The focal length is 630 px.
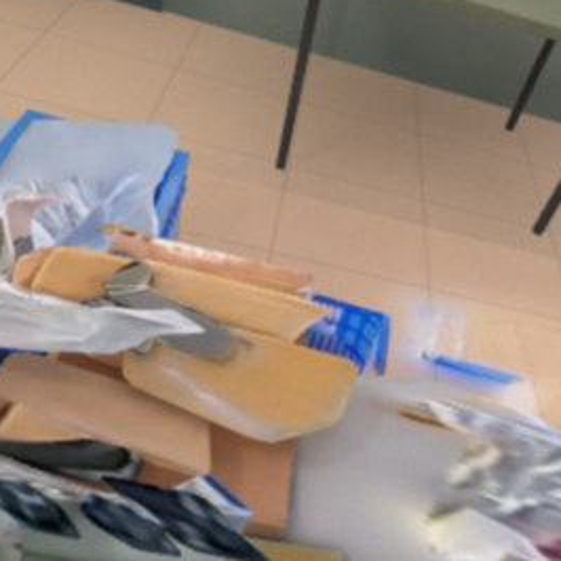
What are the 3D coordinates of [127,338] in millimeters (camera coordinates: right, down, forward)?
(-152, 61, 644)

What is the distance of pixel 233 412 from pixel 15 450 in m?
0.223

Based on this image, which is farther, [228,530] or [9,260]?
[9,260]

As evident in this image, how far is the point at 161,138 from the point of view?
145.0 centimetres

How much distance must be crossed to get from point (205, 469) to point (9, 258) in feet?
1.288

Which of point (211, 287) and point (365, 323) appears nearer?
point (211, 287)

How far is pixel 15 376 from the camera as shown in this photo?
702mm

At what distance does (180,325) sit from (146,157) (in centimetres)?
79.0

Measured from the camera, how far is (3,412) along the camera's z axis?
0.661m

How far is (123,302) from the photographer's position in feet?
2.647

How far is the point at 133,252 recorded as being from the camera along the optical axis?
984mm

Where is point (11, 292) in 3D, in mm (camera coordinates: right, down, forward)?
(-302, 18, 745)

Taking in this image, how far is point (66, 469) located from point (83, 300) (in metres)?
0.235

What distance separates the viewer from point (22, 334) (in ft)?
2.135

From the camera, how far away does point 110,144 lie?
1.429 m

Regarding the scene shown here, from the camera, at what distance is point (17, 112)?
2.659m
